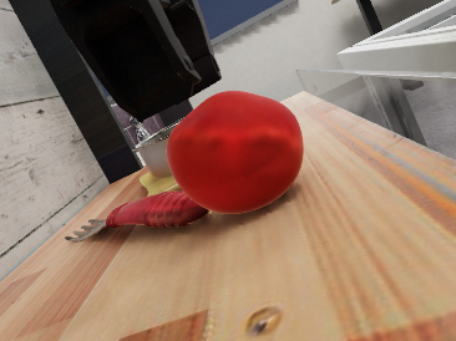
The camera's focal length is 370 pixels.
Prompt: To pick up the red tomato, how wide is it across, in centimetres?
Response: 5.2

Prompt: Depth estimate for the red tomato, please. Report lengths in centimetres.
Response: 13.6

